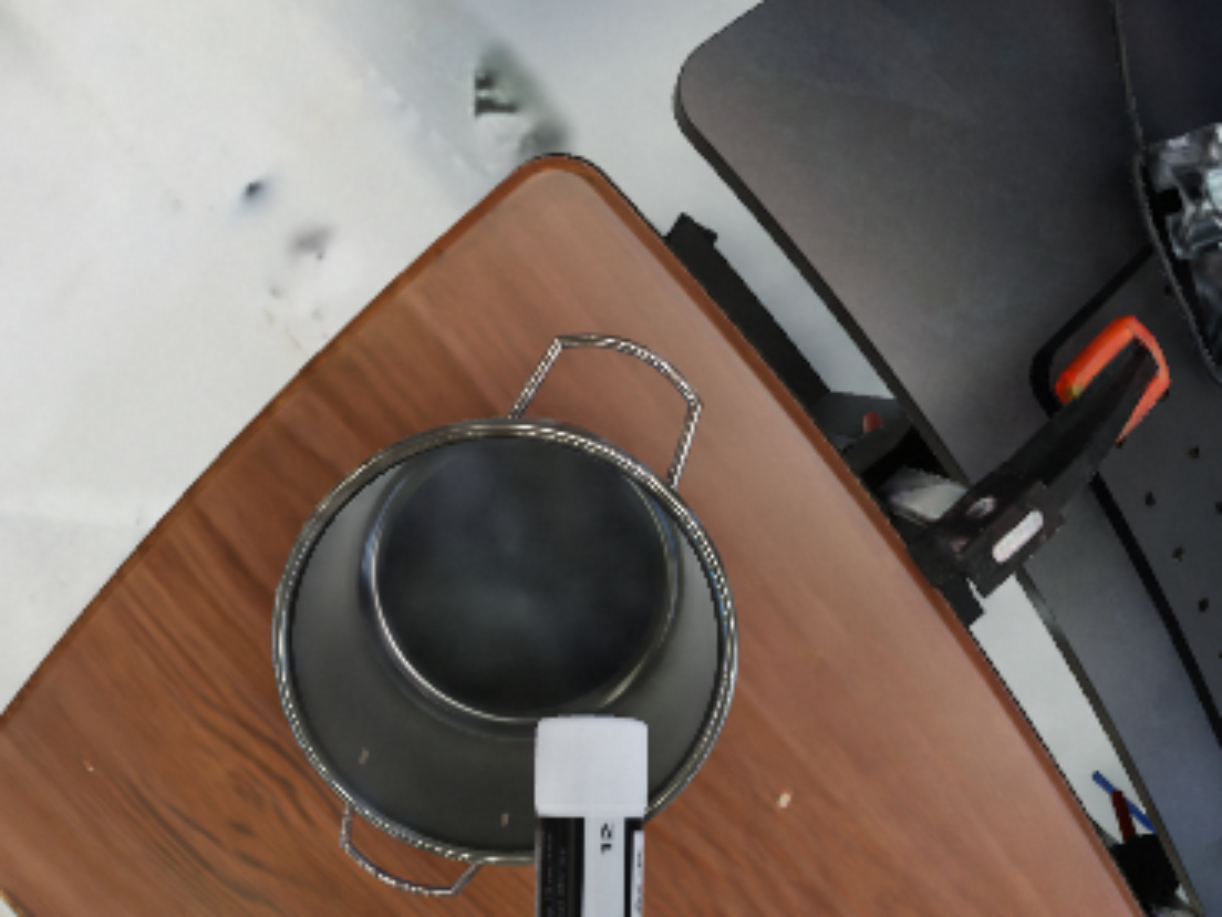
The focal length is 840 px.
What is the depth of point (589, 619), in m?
0.233
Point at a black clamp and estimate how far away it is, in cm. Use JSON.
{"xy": [1014, 529], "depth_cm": 20.6}
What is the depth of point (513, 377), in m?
0.223
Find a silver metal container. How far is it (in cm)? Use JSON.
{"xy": [503, 612], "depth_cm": 23.3}
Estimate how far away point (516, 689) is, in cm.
23.8
